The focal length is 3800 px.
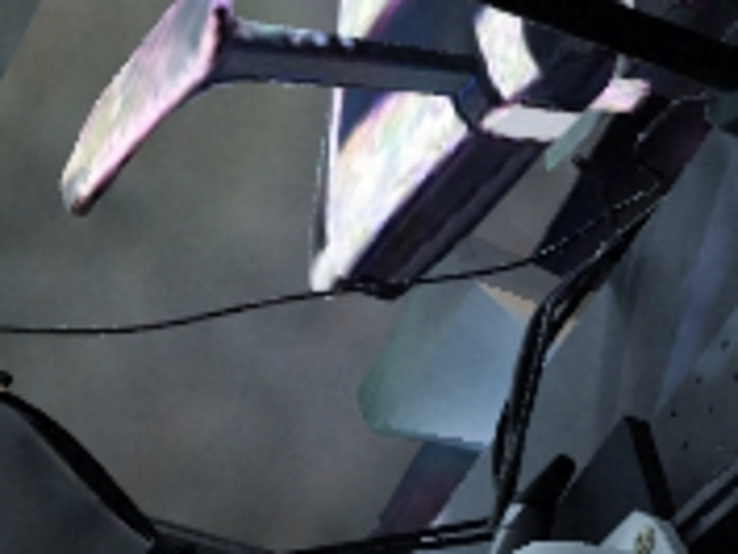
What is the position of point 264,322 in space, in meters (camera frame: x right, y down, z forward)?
(-0.107, 0.047, 3.897)

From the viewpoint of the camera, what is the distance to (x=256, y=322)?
3.894m

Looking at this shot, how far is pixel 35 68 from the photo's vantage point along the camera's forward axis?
368.0 centimetres

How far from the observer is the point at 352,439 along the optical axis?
399.9 centimetres

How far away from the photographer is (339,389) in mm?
3962

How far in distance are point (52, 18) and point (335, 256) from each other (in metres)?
0.599

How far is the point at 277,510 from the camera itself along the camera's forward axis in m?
4.027

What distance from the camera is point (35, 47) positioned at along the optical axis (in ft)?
12.035

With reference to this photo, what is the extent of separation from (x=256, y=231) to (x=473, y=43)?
2.690 ft

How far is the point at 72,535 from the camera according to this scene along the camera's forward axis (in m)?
1.840

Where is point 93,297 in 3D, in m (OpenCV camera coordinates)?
(-0.278, 0.021, 3.835)

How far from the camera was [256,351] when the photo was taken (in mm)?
3914

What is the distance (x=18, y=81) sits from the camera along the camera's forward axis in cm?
368.3

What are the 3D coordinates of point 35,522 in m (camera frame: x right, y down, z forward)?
(-0.161, 0.119, 1.830)
